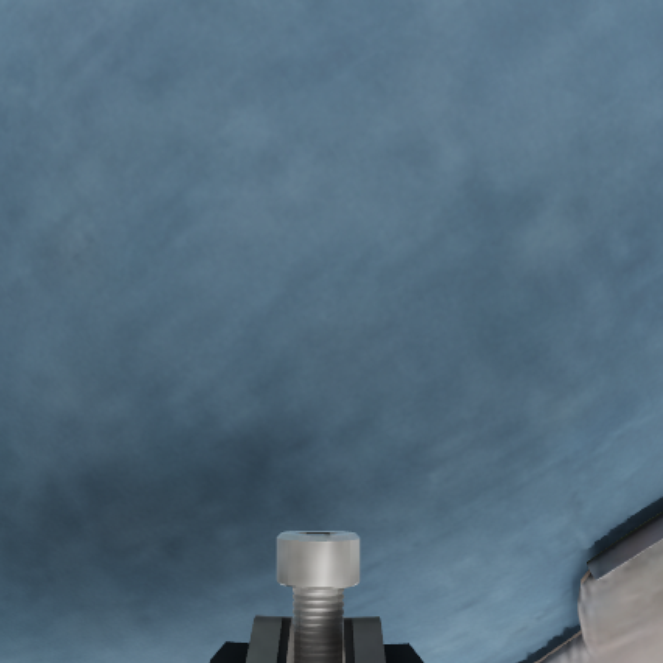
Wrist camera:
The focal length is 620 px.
The distance between the lens and the point at x=567, y=655 is 20.4 cm.
Of the point at x=651, y=645 and the point at x=310, y=573, the lower depth value goes to the point at x=310, y=573.
The camera sees the point at x=604, y=578 at a depth of 18.9 cm.
